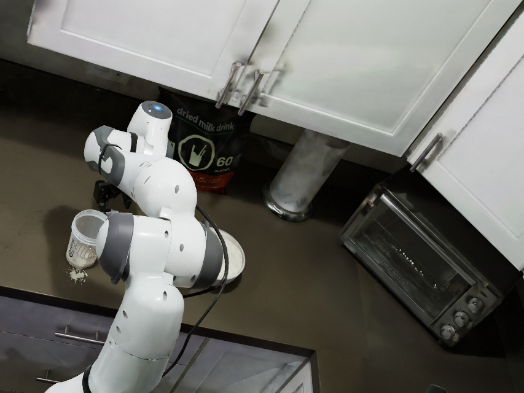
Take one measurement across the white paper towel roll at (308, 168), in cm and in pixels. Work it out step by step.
Actual size ~ 12.7 cm
Edge pixels: (288, 155), (325, 180)
Size in the image = sqrt((325 - 288)**2 + (180 - 155)**2) = 45 px
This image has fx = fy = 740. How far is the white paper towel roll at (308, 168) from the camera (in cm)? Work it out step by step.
Distance = focal length * actual size / size in the image = 740 * 12.7 / 45 = 208.8 cm
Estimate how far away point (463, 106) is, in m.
1.69
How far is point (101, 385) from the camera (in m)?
1.23
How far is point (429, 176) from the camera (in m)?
1.81
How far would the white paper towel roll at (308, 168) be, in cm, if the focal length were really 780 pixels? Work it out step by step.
Distance = focal length * actual size / size in the image = 780 * 12.7 / 45 = 220.1 cm
